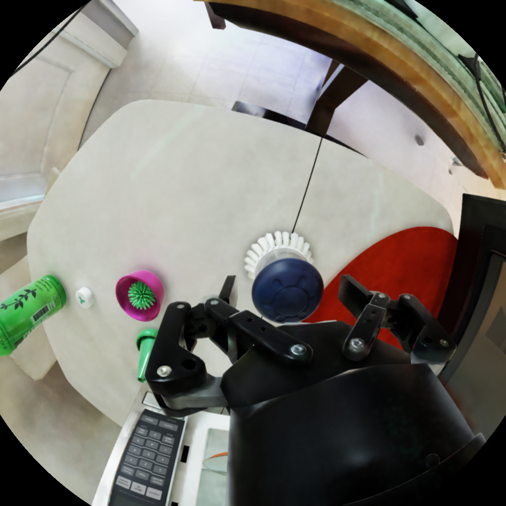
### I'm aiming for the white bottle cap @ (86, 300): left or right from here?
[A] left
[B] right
[A]

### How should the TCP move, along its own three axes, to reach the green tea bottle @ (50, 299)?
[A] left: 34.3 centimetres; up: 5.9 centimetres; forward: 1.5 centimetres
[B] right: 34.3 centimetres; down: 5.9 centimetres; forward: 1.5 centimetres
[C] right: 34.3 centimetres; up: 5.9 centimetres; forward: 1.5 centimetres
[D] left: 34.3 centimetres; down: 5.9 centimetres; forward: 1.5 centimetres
[D]

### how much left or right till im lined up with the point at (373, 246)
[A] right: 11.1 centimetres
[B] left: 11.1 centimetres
[A]

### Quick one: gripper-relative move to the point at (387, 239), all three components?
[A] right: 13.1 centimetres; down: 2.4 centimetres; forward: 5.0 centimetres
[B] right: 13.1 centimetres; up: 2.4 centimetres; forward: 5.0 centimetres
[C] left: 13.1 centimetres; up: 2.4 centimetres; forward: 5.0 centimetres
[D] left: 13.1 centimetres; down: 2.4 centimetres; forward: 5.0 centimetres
[B]

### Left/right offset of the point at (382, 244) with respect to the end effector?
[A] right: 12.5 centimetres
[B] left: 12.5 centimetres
[A]

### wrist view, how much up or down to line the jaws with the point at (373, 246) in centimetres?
up: 1.5 centimetres

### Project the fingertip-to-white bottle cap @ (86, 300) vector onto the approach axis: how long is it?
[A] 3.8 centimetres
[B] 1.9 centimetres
[A]

